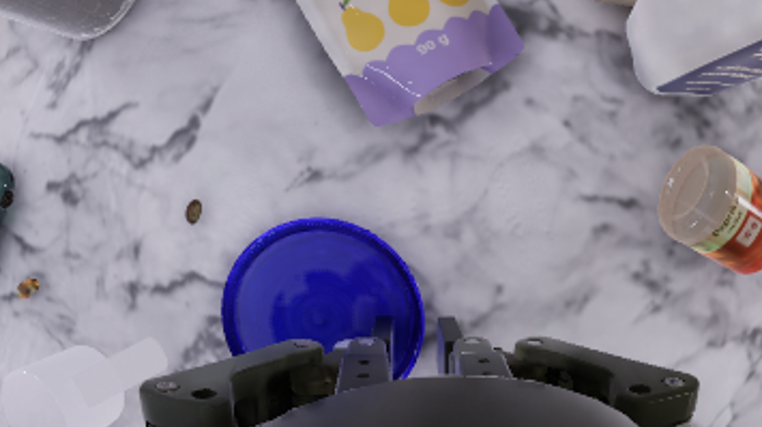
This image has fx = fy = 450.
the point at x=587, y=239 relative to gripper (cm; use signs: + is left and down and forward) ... [-7.7, -3.9, +1.1]
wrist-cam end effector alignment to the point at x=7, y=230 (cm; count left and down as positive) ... [+23.0, -3.6]
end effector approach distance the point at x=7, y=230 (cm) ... 1.1
